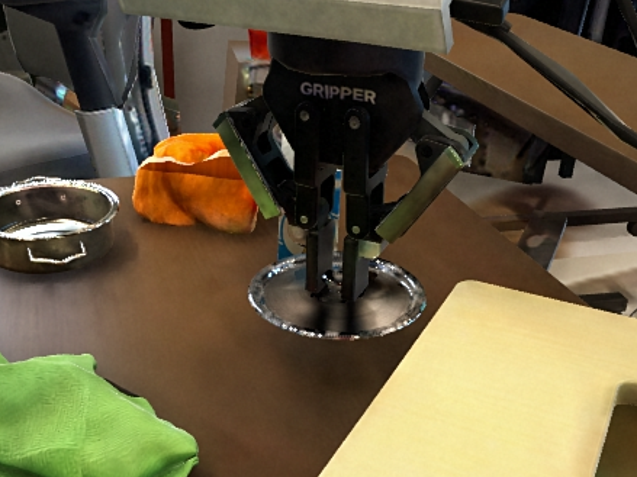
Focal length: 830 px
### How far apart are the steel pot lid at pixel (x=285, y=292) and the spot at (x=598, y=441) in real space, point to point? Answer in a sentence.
My estimate is 23.8 cm.

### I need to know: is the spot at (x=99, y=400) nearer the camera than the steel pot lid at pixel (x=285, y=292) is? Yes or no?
yes

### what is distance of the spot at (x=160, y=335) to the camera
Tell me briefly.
Maybe 48.8 cm.

